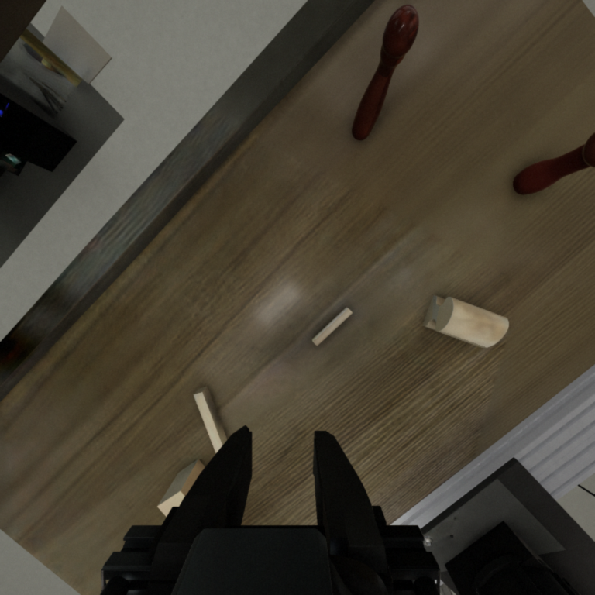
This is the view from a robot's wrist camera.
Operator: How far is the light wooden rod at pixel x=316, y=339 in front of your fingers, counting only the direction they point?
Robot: 7.6 centimetres
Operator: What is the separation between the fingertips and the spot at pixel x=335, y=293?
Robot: 12.7 centimetres
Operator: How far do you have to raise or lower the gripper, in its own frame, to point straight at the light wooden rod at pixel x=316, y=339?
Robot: 4.1 centimetres up
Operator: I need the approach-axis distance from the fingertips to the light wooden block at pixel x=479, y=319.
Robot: 5.1 centimetres
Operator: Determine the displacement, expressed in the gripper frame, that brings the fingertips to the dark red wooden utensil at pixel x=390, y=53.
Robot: 6.1 centimetres right, 22.4 centimetres up and 0.6 centimetres forward
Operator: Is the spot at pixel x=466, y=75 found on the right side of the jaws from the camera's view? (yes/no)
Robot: Yes
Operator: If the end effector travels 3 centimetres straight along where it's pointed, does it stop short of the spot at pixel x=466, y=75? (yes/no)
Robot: Yes
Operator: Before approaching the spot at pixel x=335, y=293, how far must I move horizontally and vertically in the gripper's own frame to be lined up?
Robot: 4.6 centimetres right and 8.7 centimetres up
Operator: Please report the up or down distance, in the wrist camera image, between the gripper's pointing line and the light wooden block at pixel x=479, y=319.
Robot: 6.5 centimetres up
